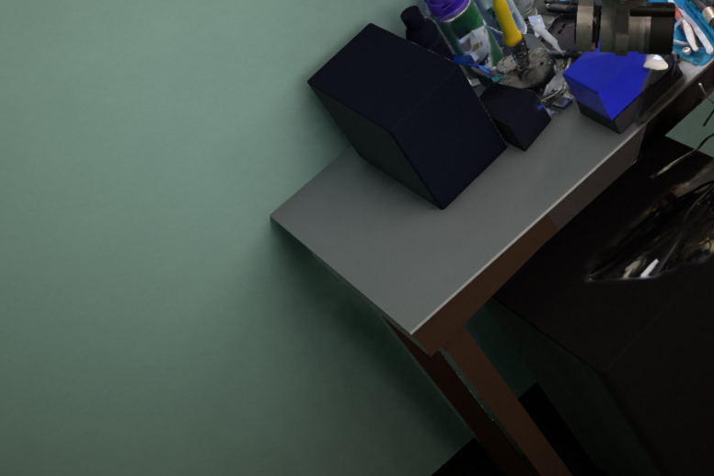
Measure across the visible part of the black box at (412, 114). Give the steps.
Actual span ≈ 28.9 cm
Edge pixels: (346, 44), (474, 179)
Span in pixels = √((474 - 346)² + (179 - 44)²) = 186 px
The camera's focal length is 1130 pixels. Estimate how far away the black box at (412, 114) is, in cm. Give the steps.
Distance = focal length · actual span / span in pixels = 1130 · 28.9 / 186 = 175.6 cm
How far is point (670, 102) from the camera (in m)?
1.58
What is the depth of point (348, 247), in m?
1.72
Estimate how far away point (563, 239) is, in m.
1.74
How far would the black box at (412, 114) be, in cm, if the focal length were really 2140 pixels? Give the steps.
Distance = focal length · actual span / span in pixels = 2140 · 28.9 / 186 = 332.5 cm
